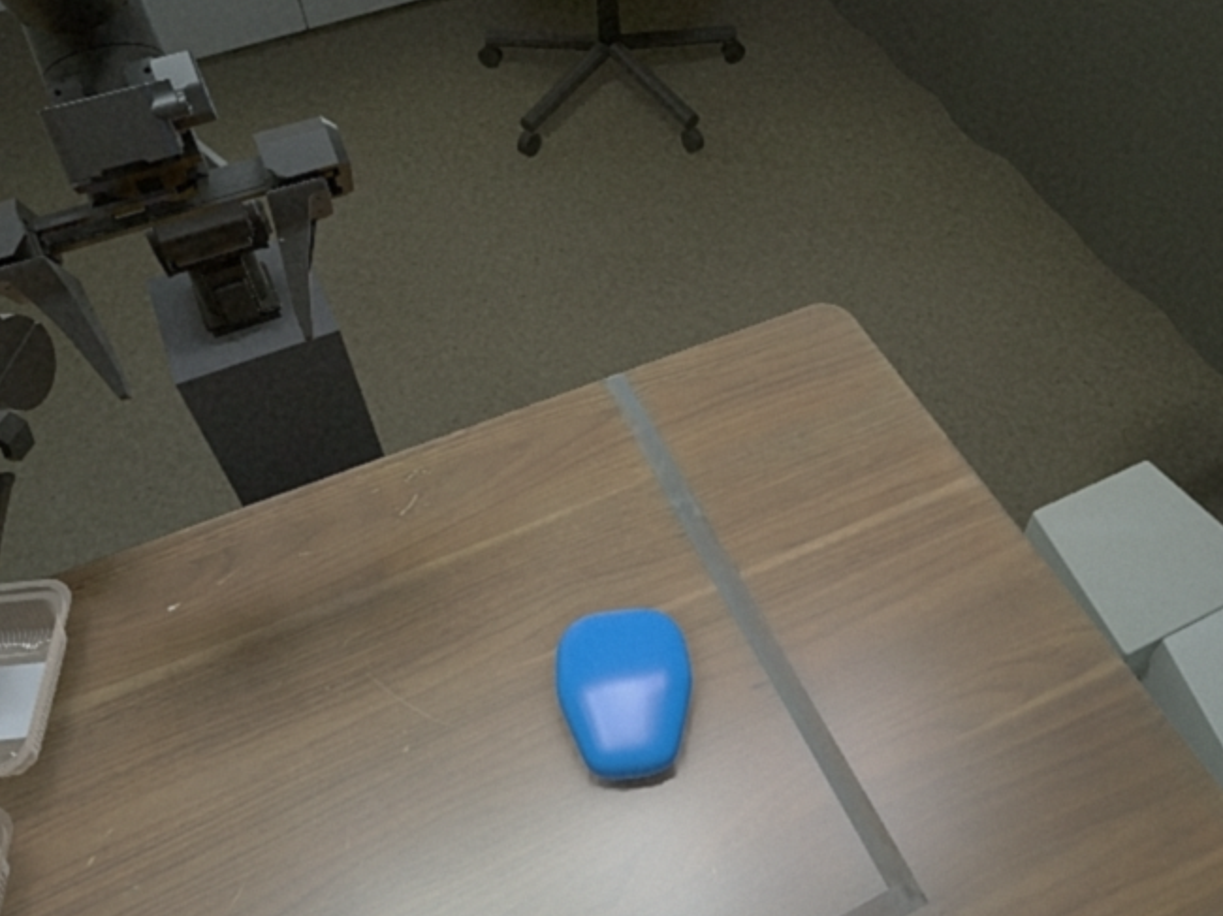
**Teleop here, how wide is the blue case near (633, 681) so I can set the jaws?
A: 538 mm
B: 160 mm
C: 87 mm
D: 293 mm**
C

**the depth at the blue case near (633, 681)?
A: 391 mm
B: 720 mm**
B

